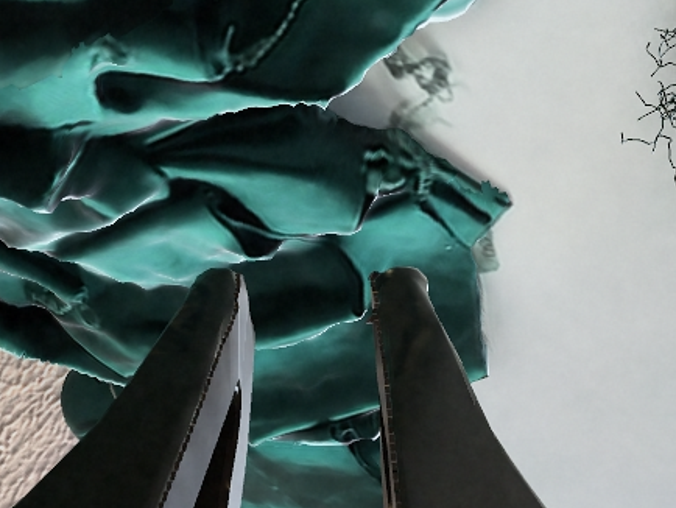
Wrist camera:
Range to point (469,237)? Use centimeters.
28.8
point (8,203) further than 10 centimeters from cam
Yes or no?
Yes.
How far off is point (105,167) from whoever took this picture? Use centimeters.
23.7
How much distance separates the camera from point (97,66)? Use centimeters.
20.4
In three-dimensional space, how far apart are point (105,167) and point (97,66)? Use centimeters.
3.8
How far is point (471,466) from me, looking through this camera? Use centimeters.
7.7
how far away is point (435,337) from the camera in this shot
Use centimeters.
9.6
